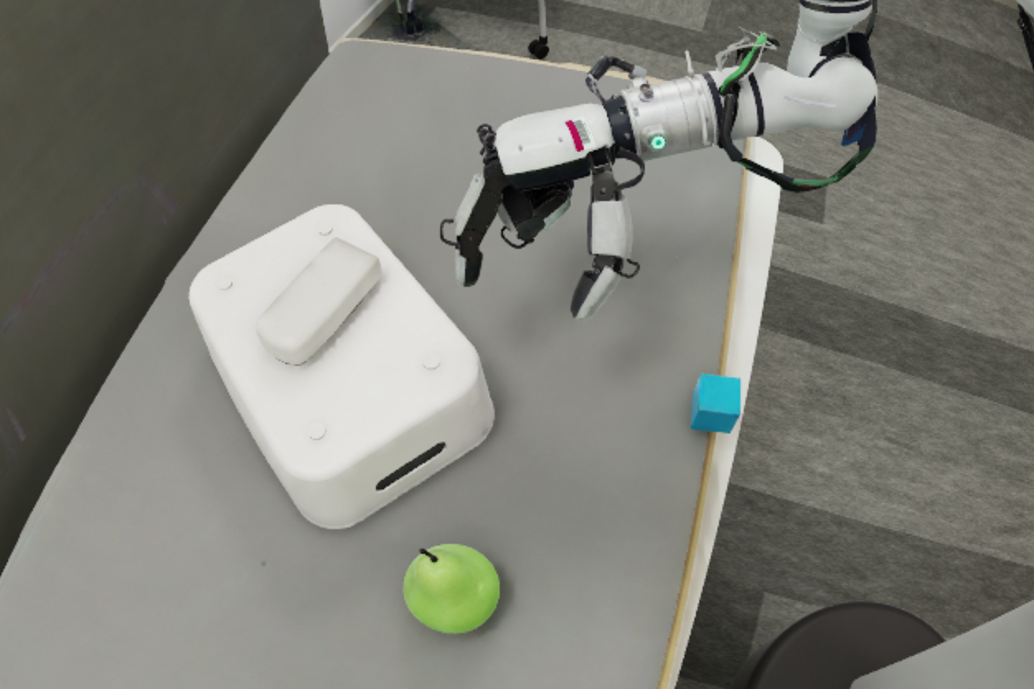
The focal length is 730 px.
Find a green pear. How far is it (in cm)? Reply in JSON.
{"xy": [464, 589], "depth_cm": 50.1}
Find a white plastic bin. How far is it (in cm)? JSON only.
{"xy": [327, 406], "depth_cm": 56.2}
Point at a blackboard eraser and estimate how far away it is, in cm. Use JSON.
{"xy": [312, 299], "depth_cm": 58.4}
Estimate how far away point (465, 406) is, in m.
0.588
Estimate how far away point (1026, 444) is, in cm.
147.1
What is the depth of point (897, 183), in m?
1.998
